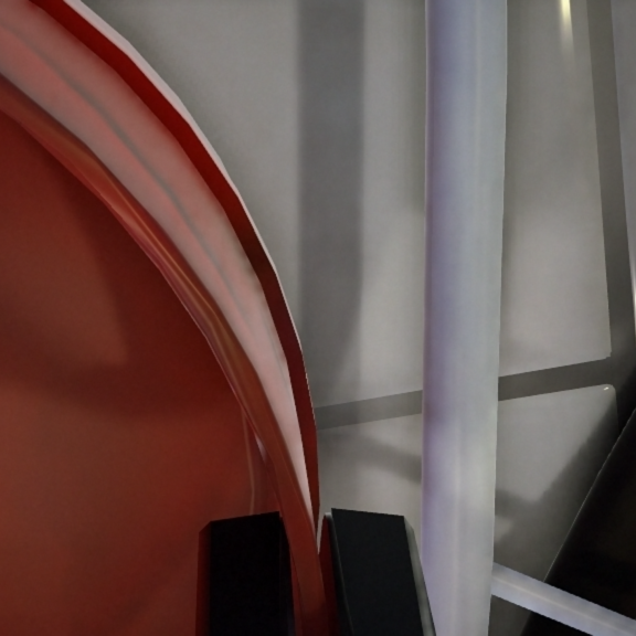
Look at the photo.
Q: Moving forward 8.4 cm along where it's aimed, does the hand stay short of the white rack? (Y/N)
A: N
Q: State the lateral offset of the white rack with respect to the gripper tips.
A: 1.6 cm to the right
